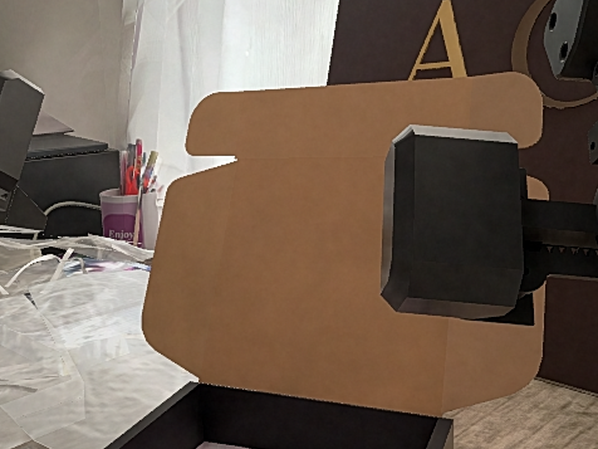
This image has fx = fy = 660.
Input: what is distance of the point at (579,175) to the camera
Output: I'd say 51.0 cm.
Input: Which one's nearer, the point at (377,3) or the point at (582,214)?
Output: Looks like the point at (582,214).
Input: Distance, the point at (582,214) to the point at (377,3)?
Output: I'd say 50.1 cm.
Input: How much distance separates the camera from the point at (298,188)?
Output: 43.1 cm or so.
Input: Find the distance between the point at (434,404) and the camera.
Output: Close to 36.1 cm.
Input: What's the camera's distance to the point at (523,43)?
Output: Maybe 55.1 cm.
